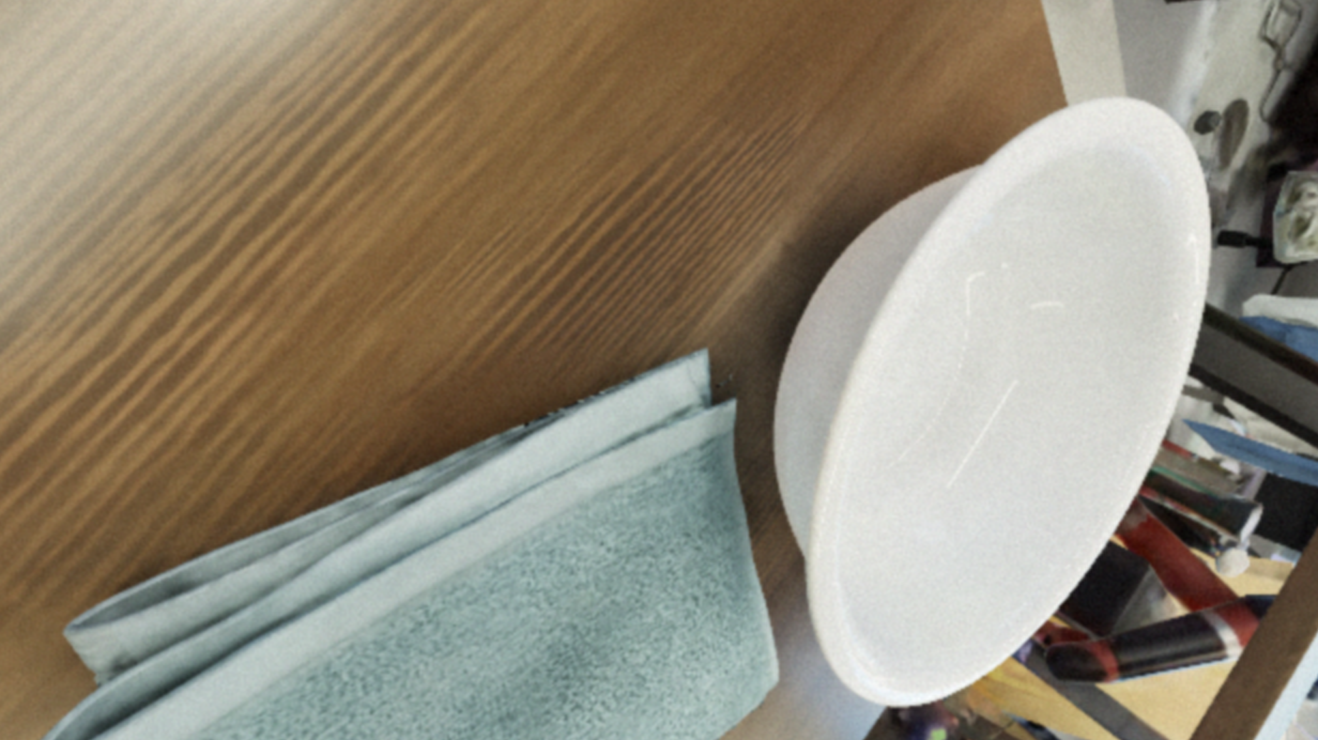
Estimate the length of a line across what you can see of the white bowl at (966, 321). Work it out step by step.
True size ≈ 18.0 cm
Opposite edges: (835, 673), (1123, 96)
Size in the image = √((1123 - 835)² + (673 - 96)²) = 645 px
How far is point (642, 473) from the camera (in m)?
0.172
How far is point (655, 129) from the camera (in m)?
0.165
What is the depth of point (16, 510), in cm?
11.7
